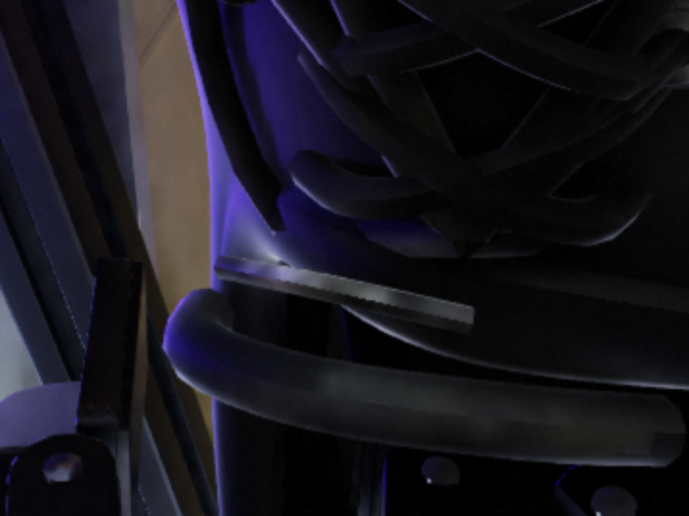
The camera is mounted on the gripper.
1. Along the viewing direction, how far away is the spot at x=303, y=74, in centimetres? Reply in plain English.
It's roughly 10.3 centimeters from the lens.
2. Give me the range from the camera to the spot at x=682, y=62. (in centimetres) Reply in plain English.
9.0 centimeters or so.
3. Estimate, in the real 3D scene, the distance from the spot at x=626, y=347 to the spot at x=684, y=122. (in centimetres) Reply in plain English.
Just about 2.1 centimeters.
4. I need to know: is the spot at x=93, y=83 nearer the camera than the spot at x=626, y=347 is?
No
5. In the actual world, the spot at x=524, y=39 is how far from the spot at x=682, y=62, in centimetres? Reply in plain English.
Just about 1.6 centimeters.
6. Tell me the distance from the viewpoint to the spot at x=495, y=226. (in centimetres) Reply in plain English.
The depth is 9.2 centimeters.
